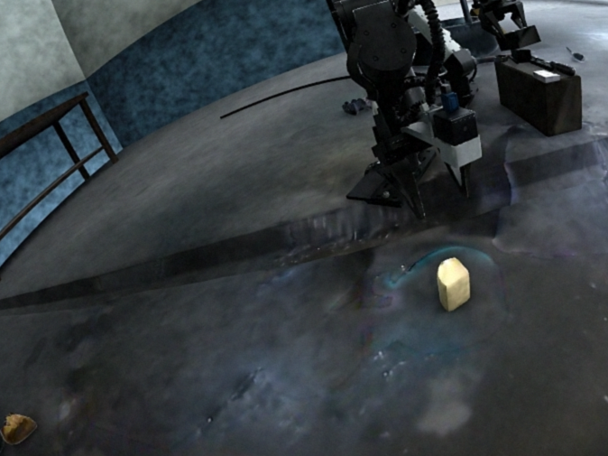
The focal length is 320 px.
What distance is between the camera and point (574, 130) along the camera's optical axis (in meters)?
0.533

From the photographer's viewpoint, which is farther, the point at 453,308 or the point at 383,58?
the point at 453,308

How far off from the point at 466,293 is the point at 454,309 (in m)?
0.025

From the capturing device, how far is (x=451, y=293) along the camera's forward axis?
35.0 centimetres

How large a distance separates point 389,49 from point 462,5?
1.323m

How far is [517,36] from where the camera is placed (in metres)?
0.501

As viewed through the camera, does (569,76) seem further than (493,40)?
No

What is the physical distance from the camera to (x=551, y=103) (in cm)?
51.0

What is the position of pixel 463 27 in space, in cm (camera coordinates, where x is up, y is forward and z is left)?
(90.5, 114.1, -71.6)

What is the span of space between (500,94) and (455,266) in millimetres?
683

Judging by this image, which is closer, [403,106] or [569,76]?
[403,106]

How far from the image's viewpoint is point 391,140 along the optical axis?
0.319 m

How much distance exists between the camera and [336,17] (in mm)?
323

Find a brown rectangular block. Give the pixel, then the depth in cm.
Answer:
[542, 105], 53.2 cm

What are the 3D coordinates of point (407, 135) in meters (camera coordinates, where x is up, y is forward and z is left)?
(0.097, 0.318, -0.108)

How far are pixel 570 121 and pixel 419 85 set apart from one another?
559mm

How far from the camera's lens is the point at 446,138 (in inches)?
10.08

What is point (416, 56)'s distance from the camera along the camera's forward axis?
1348mm
